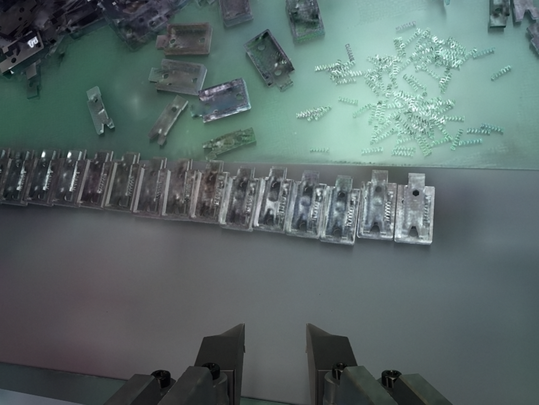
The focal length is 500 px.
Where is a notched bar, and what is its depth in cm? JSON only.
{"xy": [165, 121], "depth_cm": 30.9}
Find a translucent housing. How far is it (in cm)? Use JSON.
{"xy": [265, 59], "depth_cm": 30.6}
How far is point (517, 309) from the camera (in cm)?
24.3
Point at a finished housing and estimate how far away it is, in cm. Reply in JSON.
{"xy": [245, 196], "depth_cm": 28.1}
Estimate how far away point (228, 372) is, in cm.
14.1
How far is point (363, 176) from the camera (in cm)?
27.5
